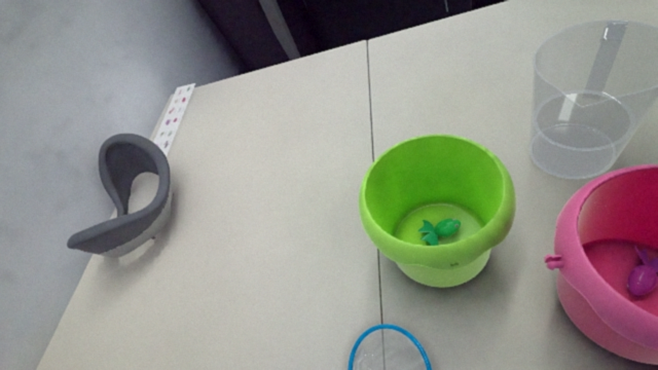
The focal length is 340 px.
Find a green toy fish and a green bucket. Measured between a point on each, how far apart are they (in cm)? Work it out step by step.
Green toy fish: pixel (447, 230), depth ≈ 32.1 cm
Green bucket: pixel (483, 186), depth ≈ 29.1 cm
Difference across the image ≈ 4.7 cm
Depth difference = 32.1 - 29.1 = 3.0 cm
Total distance = √(difference across the image² + depth difference²) = √(4.7² + 3.0²) = 5.6 cm
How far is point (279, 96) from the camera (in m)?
0.570
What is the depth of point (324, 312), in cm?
32.9
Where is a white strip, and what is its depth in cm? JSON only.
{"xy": [168, 131], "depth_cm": 61.2}
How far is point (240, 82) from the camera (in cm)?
63.7
